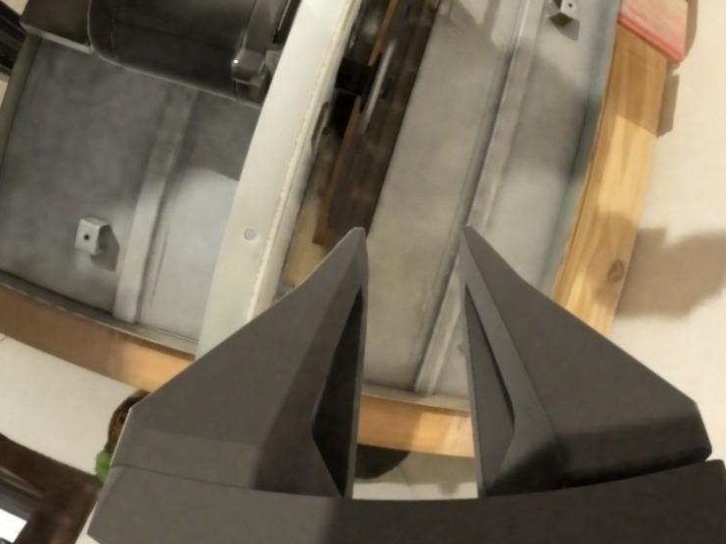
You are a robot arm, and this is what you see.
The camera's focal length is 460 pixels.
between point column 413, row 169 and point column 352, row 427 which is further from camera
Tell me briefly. The more distant is point column 413, row 169.
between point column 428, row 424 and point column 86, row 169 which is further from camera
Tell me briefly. The more distant is point column 428, row 424.
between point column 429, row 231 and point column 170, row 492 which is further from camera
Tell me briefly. The more distant is point column 429, row 231.
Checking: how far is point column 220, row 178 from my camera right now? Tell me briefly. I'd say 37.7 centimetres.
